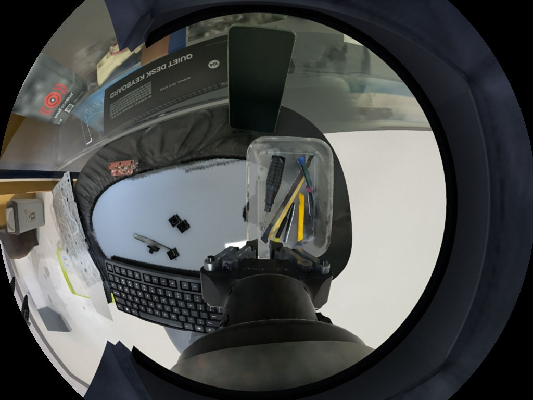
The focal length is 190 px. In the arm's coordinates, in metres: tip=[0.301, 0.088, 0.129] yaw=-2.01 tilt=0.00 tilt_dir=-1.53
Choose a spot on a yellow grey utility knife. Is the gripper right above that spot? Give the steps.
Yellow grey utility knife: at (267, 232)
Spot straight below the gripper: (262, 233)
Error right in the picture ≈ 0.008 m
Error up in the picture ≈ -0.001 m
Picture right, in the arm's axes = (cos(yaw), sin(yaw)) = (cos(-2.01), sin(-2.01)) = (-0.425, -0.905)
Picture up, in the arm's axes = (-sin(yaw), cos(yaw)) = (0.905, -0.425)
Move = error right × picture right + error up × picture up = 0.008 × (-0.425, -0.905) + (-0.001) × (0.905, -0.425) = (-0.004, -0.007) m
New position = tip + move = (0.301, 0.088) + (-0.004, -0.007) = (0.297, 0.081) m
Length of the move = √((-0.004)² + (-0.007)²) = 0.008 m
Lined up (within 0.02 m)? 0.008 < 0.02, so yes
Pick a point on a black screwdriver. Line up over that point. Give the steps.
Black screwdriver: at (275, 175)
Spot straight below the gripper: (262, 233)
Error right in the picture ≈ 0.013 m
Error up in the picture ≈ 0.086 m
Picture right, in the arm's axes = (cos(yaw), sin(yaw)) = (cos(-2.01), sin(-2.01)) = (-0.425, -0.905)
Picture up, in the arm's axes = (-sin(yaw), cos(yaw)) = (0.905, -0.425)
Move = error right × picture right + error up × picture up = 0.013 × (-0.425, -0.905) + 0.086 × (0.905, -0.425) = (0.072, -0.048) m
New position = tip + move = (0.301, 0.088) + (0.072, -0.048) = (0.373, 0.040) m
Length of the move = √(0.072² + (-0.048)²) = 0.087 m
Already lined up (within 0.02 m)? 0.087 ≥ 0.02, so no
